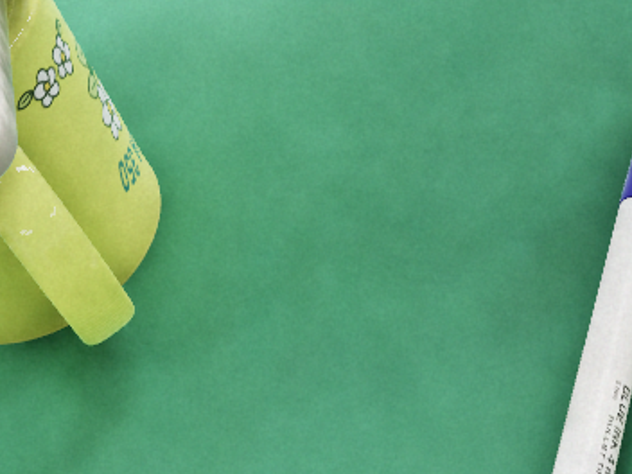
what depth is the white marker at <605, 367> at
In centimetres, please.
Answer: 27.8 centimeters
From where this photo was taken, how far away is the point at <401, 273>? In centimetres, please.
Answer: 32.7 centimeters
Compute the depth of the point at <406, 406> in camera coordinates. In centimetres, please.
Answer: 30.2 centimeters
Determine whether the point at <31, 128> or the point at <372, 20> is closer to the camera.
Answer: the point at <31, 128>
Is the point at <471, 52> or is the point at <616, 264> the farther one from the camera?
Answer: the point at <471, 52>
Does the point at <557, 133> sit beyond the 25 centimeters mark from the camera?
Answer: yes
